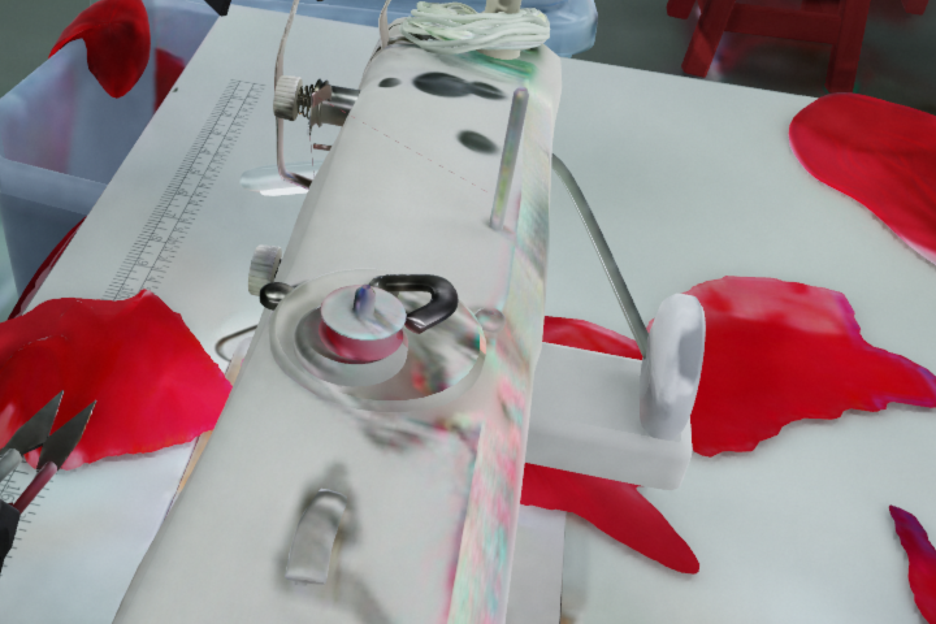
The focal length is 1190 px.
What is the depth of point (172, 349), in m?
0.615
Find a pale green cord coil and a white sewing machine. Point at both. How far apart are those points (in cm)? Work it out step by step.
Pale green cord coil: pixel (481, 30), depth ≈ 42.3 cm
White sewing machine: pixel (438, 330), depth ≈ 30.6 cm
Offset across the image ≈ 10.2 cm
Depth offset = 42.3 − 30.6 = 11.7 cm
Distance = √(offset across the image² + depth offset²) = √(10.2² + 11.7²) = 15.5 cm
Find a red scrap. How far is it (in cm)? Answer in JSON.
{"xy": [923, 198], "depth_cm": 79.8}
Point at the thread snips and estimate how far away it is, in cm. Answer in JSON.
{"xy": [29, 430], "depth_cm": 46.6}
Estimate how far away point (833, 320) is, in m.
0.678
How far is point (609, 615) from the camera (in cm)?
50.3
